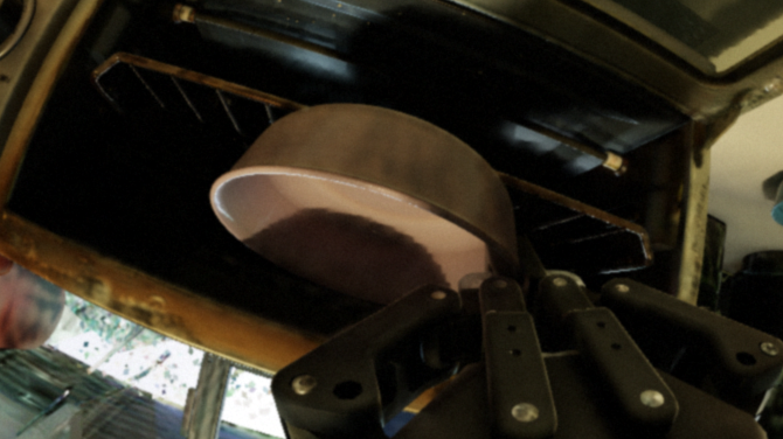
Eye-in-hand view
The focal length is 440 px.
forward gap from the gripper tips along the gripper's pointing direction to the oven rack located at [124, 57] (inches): 0.8
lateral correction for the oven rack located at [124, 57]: left
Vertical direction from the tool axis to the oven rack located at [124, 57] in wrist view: up
